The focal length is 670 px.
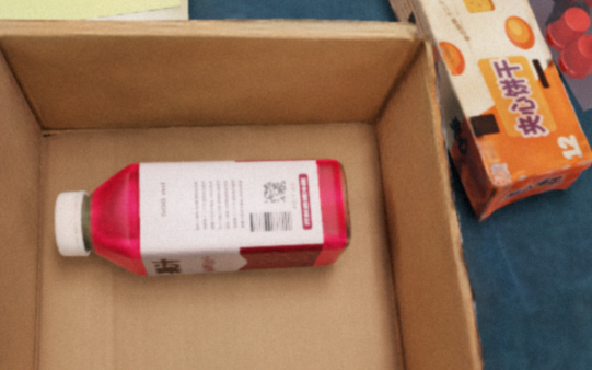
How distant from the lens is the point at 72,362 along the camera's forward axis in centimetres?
44.1

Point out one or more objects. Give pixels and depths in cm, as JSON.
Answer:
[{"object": "juice bottle", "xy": [204, 206], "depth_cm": 42.2}]

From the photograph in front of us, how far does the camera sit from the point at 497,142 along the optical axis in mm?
479

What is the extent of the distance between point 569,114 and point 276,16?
0.794ft

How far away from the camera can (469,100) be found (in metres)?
0.488

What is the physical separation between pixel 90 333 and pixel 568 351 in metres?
0.340

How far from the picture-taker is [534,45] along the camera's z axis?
1.672 ft

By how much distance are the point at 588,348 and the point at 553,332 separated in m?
0.029

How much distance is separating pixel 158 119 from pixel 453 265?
0.780ft

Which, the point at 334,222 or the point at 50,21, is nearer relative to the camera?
the point at 50,21

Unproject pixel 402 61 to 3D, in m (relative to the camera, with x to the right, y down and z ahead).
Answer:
(0.070, -0.081, 0.444)

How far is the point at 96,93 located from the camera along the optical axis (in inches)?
17.74

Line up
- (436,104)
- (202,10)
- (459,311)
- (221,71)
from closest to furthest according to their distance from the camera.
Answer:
(459,311), (436,104), (221,71), (202,10)

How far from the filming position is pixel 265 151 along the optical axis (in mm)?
508

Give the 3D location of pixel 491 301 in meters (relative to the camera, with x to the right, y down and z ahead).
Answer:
(0.146, 0.087, 0.492)

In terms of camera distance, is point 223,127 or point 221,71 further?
point 223,127

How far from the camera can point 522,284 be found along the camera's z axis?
0.500 meters

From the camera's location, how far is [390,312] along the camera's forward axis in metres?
0.477
